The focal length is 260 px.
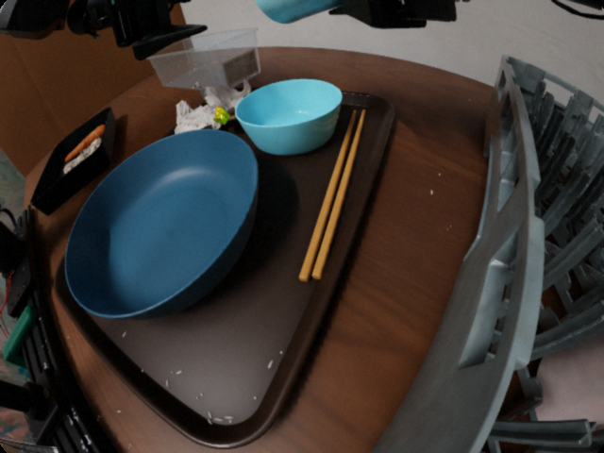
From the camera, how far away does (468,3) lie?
0.889 ft

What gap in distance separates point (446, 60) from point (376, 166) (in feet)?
1.34

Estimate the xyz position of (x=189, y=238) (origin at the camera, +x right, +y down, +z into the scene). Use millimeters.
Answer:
(-102, 11, 216)

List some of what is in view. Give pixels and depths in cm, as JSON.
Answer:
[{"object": "black tray", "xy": [93, 165], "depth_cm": 31.0}, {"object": "light blue bowl", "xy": [278, 111], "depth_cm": 31.3}, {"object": "blue plate", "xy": [196, 222], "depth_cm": 22.6}, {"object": "grey dishwasher rack", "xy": [462, 372], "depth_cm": 7.6}, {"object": "crumpled snack wrapper", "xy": [218, 110], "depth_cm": 28.1}]

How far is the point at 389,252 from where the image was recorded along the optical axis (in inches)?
7.50

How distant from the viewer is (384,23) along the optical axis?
0.12 meters

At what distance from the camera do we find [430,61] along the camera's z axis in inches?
16.47

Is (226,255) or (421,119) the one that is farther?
(421,119)

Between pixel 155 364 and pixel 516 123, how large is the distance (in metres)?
0.32

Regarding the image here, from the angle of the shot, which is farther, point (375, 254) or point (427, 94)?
point (427, 94)

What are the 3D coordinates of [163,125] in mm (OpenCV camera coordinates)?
(-246, -179, 388)

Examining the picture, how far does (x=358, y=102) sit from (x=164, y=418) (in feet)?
1.29

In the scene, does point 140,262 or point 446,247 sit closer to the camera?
point 446,247

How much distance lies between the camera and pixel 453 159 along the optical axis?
0.24m

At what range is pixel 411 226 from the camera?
20.1cm

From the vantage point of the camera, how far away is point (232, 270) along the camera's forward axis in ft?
0.64

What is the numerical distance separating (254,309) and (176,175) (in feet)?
0.61

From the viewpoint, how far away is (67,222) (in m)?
0.28
